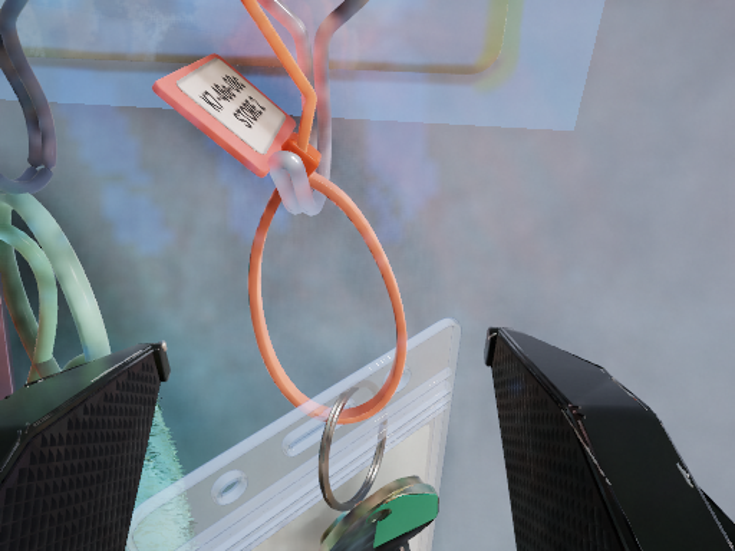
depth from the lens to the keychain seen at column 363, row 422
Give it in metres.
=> Maybe 0.104 metres.
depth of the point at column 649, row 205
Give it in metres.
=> Maybe 0.092 metres.
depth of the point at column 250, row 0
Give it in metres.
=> Maybe 0.066 metres.
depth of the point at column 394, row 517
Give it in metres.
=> Maybe 0.108 metres.
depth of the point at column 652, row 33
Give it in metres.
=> Maybe 0.077 metres.
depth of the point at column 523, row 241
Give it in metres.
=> Maybe 0.099 metres.
